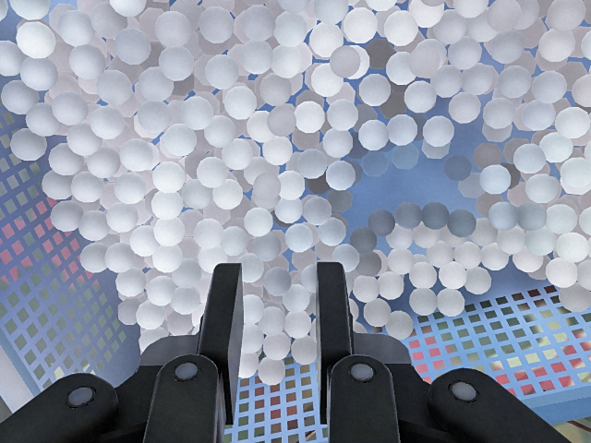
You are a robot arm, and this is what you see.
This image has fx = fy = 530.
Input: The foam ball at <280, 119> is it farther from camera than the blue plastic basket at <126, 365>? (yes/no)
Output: No
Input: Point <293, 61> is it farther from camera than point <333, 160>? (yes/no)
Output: No
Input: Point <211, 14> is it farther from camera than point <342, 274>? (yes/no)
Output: Yes
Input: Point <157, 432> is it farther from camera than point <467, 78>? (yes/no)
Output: No
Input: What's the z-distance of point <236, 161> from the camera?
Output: Along the camera's viewing axis, point <236, 161> is 6.9 inches out.
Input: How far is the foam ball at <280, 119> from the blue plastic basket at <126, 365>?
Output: Going straight from the foam ball at <280, 119> to the blue plastic basket at <126, 365> covers 4.8 inches.
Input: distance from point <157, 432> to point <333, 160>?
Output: The Euclidean distance from point <157, 432> to point <333, 160> measures 5.0 inches.
